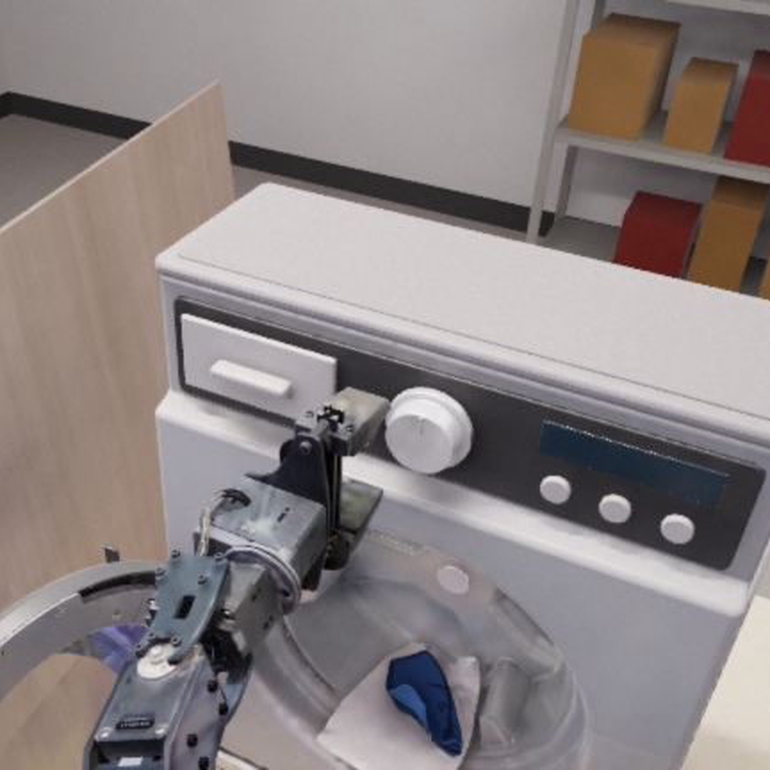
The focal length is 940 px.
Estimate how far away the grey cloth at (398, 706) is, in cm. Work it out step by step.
Physical size ≈ 10.6 cm
Opposite edges: (339, 706), (475, 706)
Size in the image = 475 - 339 = 136 px
Depth = focal length * physical size / size in the image = 940 * 10.6 / 136 = 73.3 cm
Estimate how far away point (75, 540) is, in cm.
136.3
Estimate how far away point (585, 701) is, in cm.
55.6
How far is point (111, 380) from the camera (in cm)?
140.4
